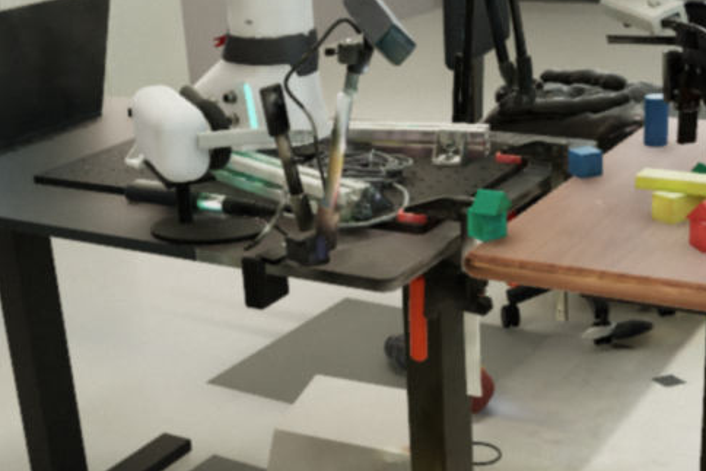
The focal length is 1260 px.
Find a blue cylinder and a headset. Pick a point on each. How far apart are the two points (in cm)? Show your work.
Blue cylinder: at (652, 126), depth ≈ 156.8 cm
Headset: at (183, 140), depth ≈ 140.5 cm
Gap across the image ≈ 56.4 cm
Depth gap = 156.8 − 140.5 = 16.3 cm
Total distance = √(gap across the image² + depth gap²) = √(56.4² + 16.3²) = 58.7 cm
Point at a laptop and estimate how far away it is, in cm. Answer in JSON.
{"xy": [35, 89], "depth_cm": 194.3}
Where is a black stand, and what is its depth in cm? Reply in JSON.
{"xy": [203, 229], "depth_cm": 149.4}
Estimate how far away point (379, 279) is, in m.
1.331
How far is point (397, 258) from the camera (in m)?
1.385
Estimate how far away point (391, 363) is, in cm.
281.4
